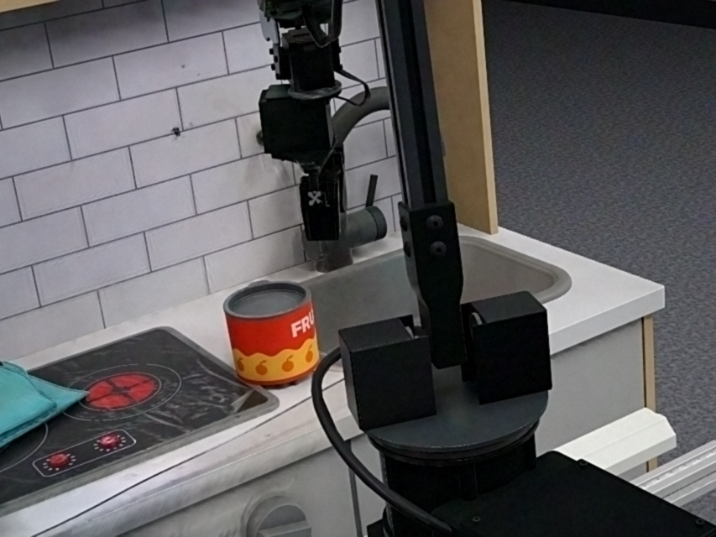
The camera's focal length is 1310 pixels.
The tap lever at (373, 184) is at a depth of 1.19 m.
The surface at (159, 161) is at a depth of 1.09 m.
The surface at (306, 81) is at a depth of 0.93 m.
